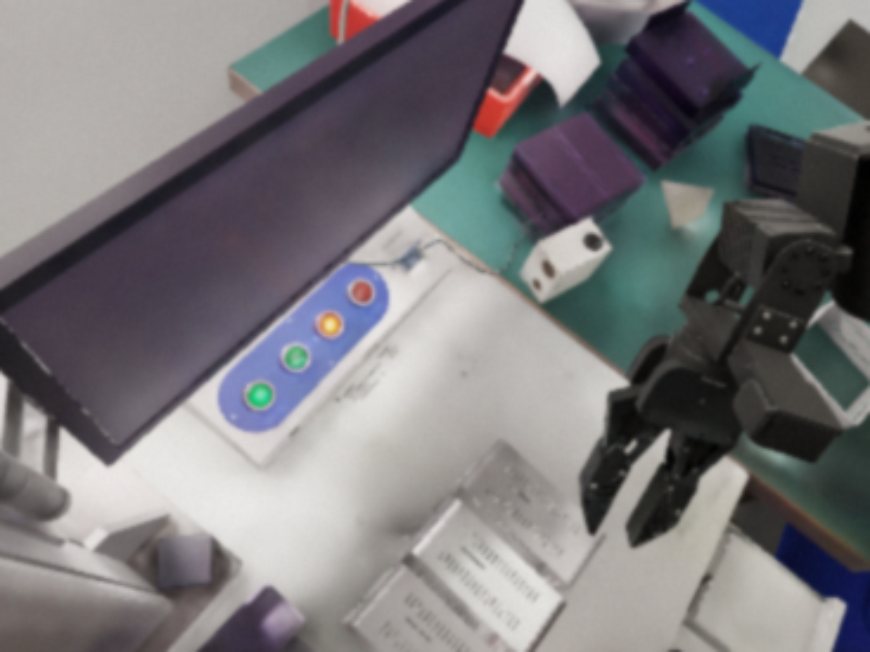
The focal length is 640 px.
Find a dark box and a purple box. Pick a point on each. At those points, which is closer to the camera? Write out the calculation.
Dark box: at (667, 34), depth ≈ 89.3 cm
Purple box: at (565, 162), depth ≈ 79.5 cm
Compare the depths: 79.5 < 89.3
Closer to the camera: purple box
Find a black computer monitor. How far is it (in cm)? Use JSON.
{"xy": [105, 283], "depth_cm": 30.9}
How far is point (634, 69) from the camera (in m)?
0.876
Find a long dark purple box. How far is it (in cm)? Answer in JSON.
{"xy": [259, 634], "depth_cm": 54.9}
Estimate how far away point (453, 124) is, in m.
0.592
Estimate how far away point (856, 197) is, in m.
0.413
